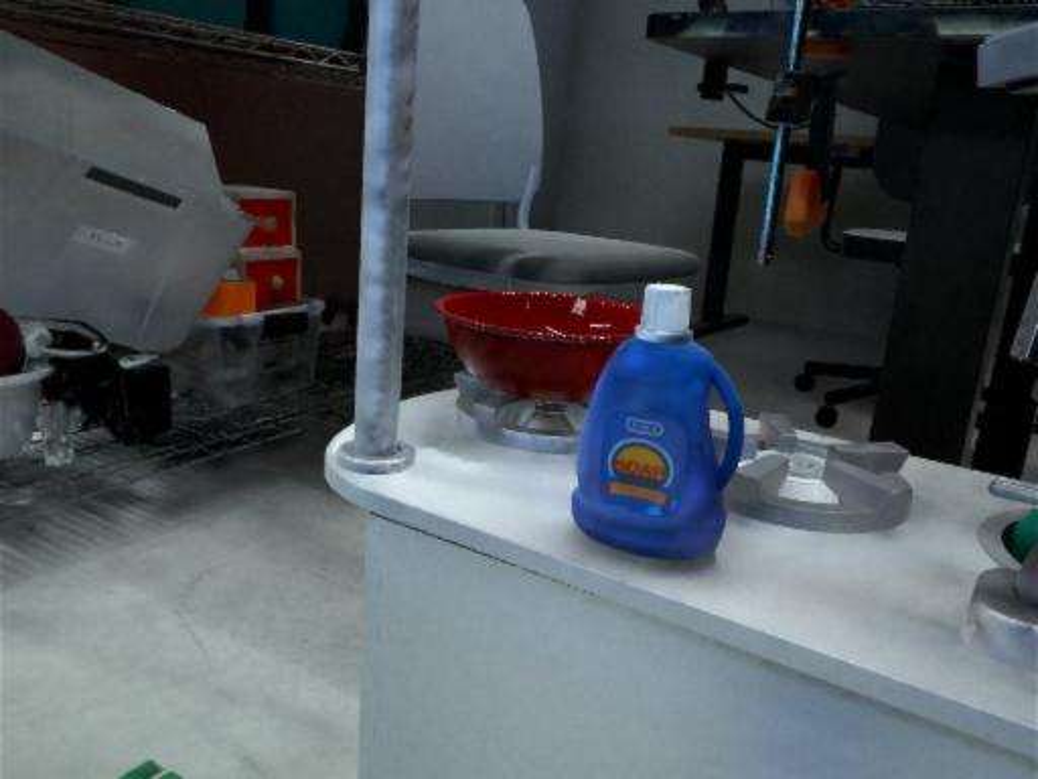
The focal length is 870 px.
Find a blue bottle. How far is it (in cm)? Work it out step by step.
Pixel: (641, 483)
Edges: (635, 555), (683, 344)
Size in the image = √((683 - 635)² + (555 - 344)²) = 216 px
Actual size ≈ 9.9 cm
Depth = focal length × actual size / size in the image = 870 × 9.9 / 216 = 39.9 cm
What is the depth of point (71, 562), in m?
1.260
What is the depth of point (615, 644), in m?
0.400
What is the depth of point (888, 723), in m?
0.337
